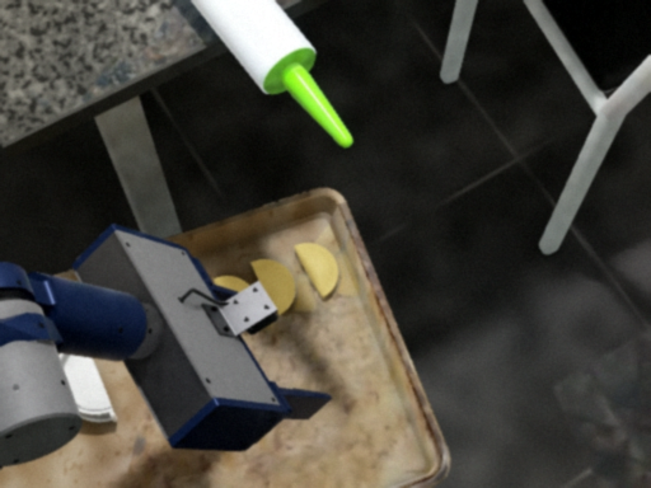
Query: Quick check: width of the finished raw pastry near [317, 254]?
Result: 3.1 centimeters wide.
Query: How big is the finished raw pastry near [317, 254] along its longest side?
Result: I'd guess 5.1 centimeters.
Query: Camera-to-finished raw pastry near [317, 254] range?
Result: 102.7 centimeters from the camera.
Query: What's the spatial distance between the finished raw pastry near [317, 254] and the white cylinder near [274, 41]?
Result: It comes to 30.9 centimeters.
